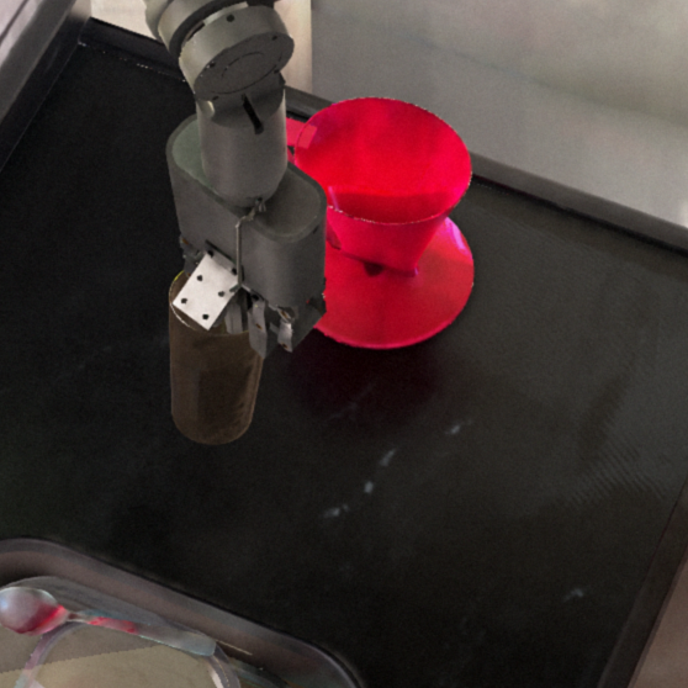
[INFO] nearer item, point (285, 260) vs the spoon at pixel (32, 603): point (285, 260)
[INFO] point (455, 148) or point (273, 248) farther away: point (455, 148)
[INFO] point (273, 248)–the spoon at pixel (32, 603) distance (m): 0.42
